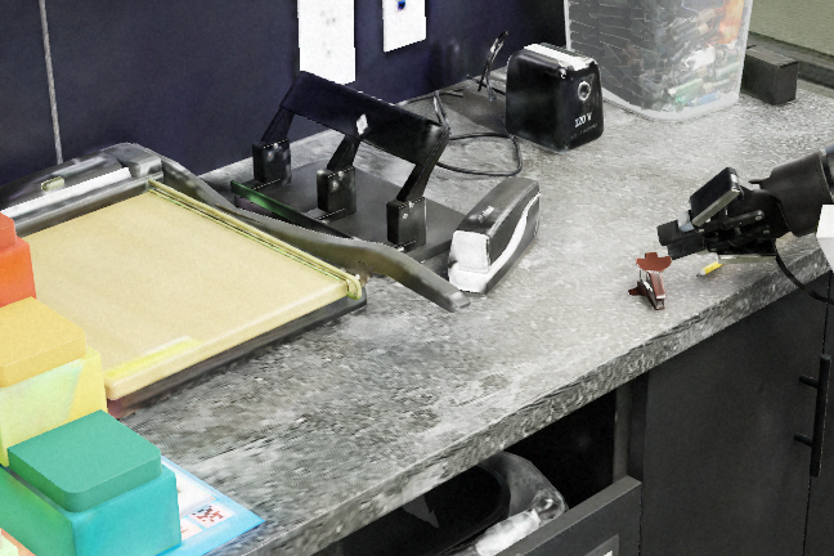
<question>How wide does the hand have to open to take the black electric pencil sharpener located at (545, 92) (meters)? A rough figure will do.</question>
<answer>0.1</answer>
<question>Camera-to-black electric pencil sharpener located at (545, 92) range (meters)? A rough figure will do.</question>
<answer>2.1</answer>
<question>Give me the depth of the dark red staple remover located at (655, 287). (Unit: meters) A rough figure will do.</question>
<answer>1.8</answer>
